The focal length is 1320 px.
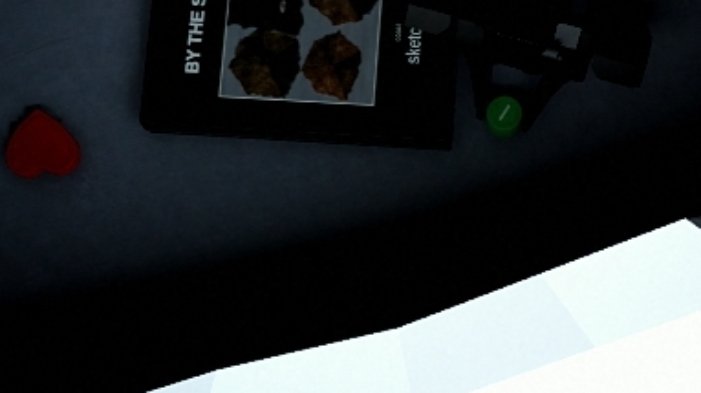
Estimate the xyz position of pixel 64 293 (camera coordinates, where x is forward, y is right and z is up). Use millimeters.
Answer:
(1060, -227, -77)

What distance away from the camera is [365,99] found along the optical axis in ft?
3.393

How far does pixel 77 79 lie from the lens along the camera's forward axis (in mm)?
1096

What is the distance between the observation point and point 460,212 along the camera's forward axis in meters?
1.043

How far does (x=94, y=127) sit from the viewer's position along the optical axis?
1.086 metres

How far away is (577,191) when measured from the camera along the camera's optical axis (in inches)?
40.84

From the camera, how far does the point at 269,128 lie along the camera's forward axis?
103.8cm

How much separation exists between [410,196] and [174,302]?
205 millimetres

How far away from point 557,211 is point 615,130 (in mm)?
81

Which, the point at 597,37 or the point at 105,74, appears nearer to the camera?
the point at 597,37

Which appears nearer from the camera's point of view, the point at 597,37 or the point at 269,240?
the point at 597,37

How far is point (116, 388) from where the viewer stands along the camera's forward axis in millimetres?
1040

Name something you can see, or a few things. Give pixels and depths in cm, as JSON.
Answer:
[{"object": "black book", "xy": [337, 46], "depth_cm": 104.5}, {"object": "green cylinder", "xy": [500, 127], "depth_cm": 102.5}, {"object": "red heart block", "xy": [57, 154], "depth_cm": 106.7}]

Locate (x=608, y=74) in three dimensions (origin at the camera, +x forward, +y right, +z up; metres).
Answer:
(0.959, 0.190, 0.090)

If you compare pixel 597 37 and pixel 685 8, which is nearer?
pixel 597 37

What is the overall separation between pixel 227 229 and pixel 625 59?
341 mm

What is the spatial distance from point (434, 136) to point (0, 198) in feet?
1.171

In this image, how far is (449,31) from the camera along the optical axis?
1.038 metres
